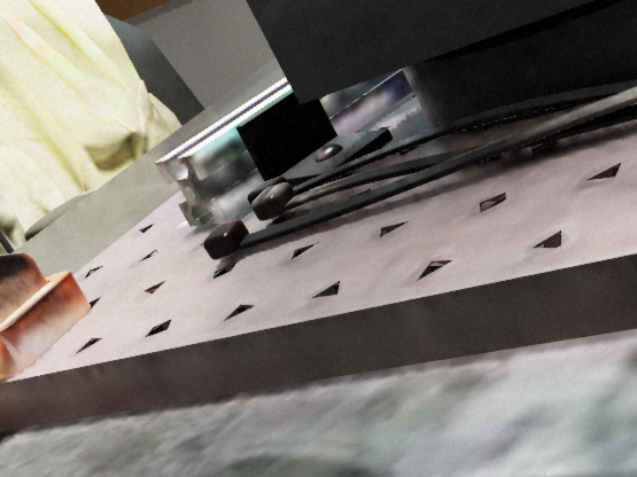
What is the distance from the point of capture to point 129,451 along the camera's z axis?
0.876 ft

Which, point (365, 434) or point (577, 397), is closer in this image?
point (577, 397)

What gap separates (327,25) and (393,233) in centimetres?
6.7

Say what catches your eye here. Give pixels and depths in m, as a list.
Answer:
- long thin dark strips [219,247]: 0.309 m

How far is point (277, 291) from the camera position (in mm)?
272

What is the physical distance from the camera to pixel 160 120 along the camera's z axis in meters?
1.436

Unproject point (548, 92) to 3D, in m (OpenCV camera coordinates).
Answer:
(0.050, -0.032, 0.291)

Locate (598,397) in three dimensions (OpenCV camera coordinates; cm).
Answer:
(4.1, 2.3, 19.4)

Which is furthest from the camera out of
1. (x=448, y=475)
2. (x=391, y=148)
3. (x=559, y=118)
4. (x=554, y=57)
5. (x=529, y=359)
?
(x=391, y=148)

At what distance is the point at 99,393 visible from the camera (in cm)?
29.3

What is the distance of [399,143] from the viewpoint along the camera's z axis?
0.307m

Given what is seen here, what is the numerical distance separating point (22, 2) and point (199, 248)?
1118 millimetres

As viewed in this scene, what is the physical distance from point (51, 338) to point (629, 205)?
6.12 inches

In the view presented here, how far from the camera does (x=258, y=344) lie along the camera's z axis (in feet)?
0.842

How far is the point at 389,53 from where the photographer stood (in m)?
0.308

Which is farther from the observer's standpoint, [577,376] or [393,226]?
[393,226]

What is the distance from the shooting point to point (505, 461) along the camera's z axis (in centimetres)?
19.0

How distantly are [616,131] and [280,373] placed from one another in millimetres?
80
